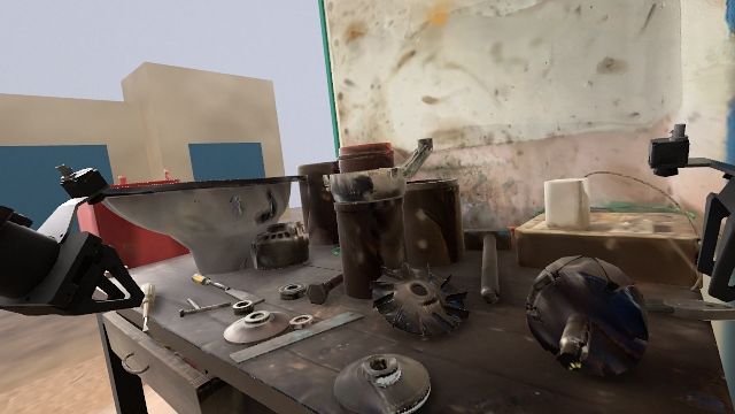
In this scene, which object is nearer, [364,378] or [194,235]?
[364,378]

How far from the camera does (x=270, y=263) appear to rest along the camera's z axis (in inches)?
25.63

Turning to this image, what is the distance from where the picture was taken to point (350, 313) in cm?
41.8

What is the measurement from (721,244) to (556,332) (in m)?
0.166

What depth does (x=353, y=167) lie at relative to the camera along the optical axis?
28.95 inches

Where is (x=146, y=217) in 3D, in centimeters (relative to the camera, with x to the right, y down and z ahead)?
(-38.4, 1.9, 58.8)

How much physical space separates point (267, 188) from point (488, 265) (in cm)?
43.6

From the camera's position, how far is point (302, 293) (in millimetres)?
496

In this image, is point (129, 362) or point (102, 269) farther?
point (129, 362)

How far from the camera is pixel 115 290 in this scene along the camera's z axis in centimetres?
37.9

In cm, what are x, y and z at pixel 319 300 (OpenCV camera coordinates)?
(-6.5, 12.7, 45.9)

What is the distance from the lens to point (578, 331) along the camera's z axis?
231 mm

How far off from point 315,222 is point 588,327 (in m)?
0.652

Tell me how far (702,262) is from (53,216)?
0.640 meters

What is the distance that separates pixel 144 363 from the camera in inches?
18.80

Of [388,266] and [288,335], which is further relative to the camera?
[388,266]

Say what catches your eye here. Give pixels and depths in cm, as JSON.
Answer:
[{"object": "white block", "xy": [558, 199], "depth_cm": 48.7}, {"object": "dark alternator fan", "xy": [423, 316], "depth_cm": 35.9}, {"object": "steel alternator rotor", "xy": [585, 332], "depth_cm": 23.3}, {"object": "steel hammer", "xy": [496, 237], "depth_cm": 62.8}, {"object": "large grey metal container", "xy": [195, 217], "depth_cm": 59.2}, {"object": "metal pulley", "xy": [262, 323], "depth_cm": 39.5}]

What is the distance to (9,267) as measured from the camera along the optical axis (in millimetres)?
266
